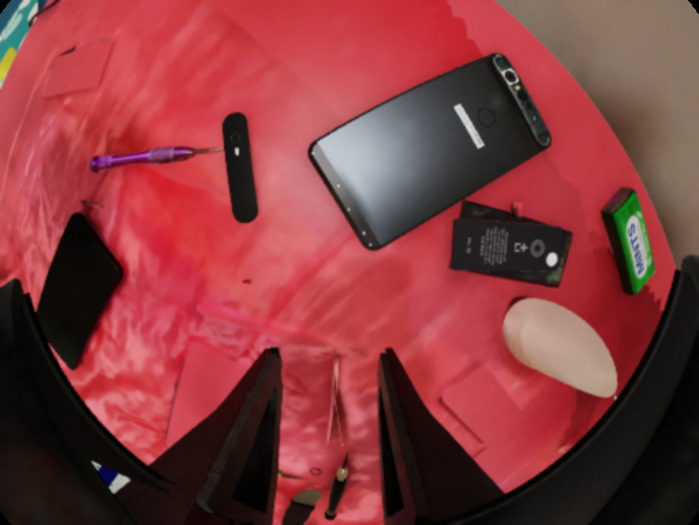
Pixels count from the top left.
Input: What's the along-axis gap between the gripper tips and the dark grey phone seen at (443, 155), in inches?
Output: Approx. 4.2 in
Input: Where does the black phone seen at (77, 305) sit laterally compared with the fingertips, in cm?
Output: Left: 23.3 cm
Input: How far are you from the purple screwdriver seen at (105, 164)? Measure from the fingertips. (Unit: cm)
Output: Approx. 21.6 cm
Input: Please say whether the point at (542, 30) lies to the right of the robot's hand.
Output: Yep
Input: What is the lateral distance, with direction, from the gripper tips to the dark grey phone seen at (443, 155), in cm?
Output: Right: 6.4 cm
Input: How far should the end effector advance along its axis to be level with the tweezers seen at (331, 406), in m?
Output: Approx. 0.035 m
